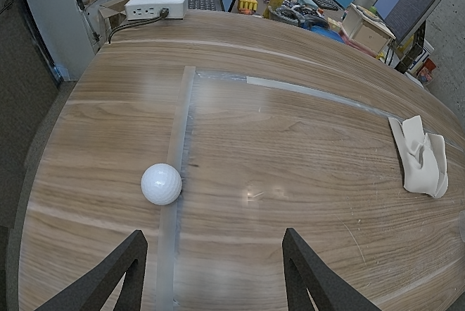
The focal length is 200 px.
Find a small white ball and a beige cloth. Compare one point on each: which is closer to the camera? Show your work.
Small white ball: pixel (163, 176), depth ≈ 18.3 cm
Beige cloth: pixel (429, 158), depth ≈ 25.2 cm
Depths: 18.3 < 25.2
Answer: small white ball
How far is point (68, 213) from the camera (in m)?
0.191
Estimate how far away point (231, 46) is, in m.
0.342
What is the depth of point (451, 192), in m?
0.305
